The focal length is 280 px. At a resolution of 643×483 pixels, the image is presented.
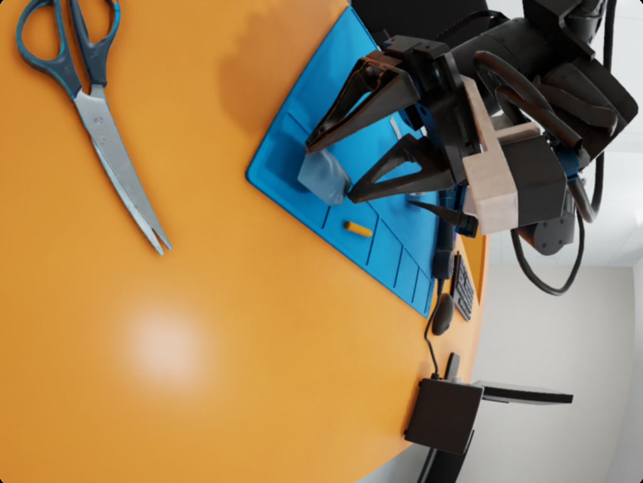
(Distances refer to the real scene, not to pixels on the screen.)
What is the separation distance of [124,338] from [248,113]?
156mm

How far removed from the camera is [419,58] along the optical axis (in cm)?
14.1

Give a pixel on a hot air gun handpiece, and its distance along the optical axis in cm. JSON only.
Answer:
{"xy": [440, 270], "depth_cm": 47.1}

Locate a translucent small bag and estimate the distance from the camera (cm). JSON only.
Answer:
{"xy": [316, 168], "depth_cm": 17.9}

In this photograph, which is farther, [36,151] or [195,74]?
[195,74]

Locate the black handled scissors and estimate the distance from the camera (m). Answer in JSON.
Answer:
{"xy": [63, 70], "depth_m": 0.067}

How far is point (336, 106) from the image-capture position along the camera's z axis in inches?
6.52

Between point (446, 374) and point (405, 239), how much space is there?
0.585 meters

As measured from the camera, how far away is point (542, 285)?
0.812 feet

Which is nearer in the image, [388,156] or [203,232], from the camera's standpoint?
[203,232]

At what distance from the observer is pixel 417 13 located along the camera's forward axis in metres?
0.628

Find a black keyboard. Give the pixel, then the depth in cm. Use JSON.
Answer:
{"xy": [462, 289], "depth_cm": 72.6}

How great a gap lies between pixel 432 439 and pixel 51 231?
61.0 centimetres

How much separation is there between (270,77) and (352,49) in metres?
0.155

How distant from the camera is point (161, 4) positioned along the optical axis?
104mm

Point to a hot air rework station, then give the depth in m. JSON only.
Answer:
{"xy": [450, 409], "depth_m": 0.421}

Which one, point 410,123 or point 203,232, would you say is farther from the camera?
point 410,123

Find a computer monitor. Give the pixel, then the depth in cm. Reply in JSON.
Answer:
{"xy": [510, 390], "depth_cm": 49.6}

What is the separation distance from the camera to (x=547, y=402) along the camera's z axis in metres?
0.435

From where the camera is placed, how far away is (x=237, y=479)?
15.3 centimetres

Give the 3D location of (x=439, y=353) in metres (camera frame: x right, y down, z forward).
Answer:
(0.304, 0.286, 0.623)

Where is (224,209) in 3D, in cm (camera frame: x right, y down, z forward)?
(-5.8, -1.9, 15.8)

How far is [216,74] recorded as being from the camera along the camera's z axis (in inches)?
5.71
